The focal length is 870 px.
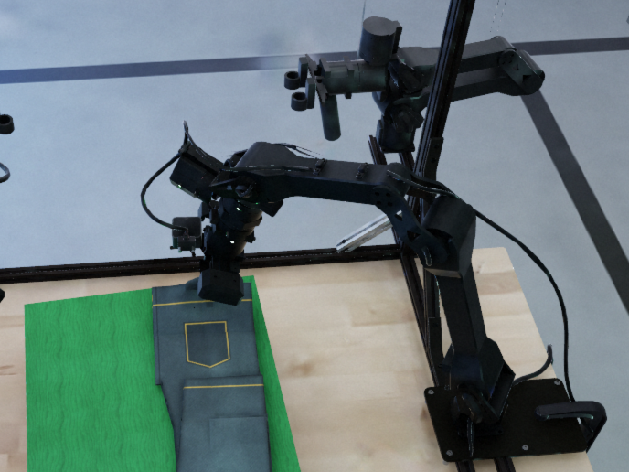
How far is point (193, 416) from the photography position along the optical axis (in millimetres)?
1174

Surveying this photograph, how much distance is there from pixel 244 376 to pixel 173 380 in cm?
10.2

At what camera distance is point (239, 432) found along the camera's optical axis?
1.16m

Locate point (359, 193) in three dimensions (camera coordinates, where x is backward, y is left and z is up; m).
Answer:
(-1.063, -0.054, 0.051)

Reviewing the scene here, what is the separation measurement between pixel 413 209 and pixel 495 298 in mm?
216

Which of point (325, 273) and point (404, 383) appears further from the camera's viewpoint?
point (325, 273)

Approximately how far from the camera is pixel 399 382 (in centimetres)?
137.5

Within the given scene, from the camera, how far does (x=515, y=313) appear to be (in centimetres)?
148.9

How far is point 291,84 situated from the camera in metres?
1.57

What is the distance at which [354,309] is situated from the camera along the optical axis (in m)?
1.47

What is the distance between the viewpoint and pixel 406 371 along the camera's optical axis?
139.0cm

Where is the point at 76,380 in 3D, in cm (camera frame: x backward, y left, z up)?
(-121.9, 34.2, -20.8)

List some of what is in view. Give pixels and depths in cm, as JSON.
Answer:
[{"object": "denim trousers", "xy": [221, 345], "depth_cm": 127.0}]

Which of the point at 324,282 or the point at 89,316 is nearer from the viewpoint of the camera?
the point at 89,316

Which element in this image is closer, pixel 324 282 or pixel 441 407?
pixel 441 407

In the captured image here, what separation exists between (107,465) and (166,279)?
1.379ft

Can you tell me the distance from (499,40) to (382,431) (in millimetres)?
752

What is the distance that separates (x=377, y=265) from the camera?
154.0cm
